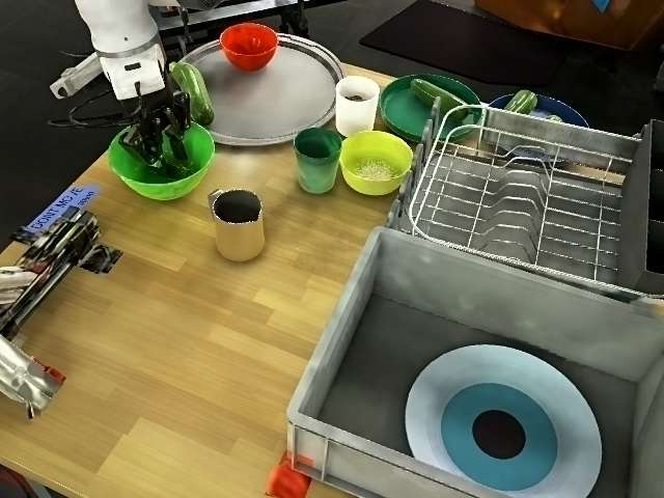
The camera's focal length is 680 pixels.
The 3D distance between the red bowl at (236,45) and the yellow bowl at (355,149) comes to 368 mm.
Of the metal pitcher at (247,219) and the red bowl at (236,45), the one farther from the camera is the red bowl.
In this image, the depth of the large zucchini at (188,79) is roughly 1199 mm.
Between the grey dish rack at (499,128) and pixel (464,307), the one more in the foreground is pixel (464,307).
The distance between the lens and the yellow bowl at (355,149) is 1129 mm.
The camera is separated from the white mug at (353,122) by 1148 mm.
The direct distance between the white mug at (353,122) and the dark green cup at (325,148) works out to 93 mm.
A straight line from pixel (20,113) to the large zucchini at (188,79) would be 1444 mm long.
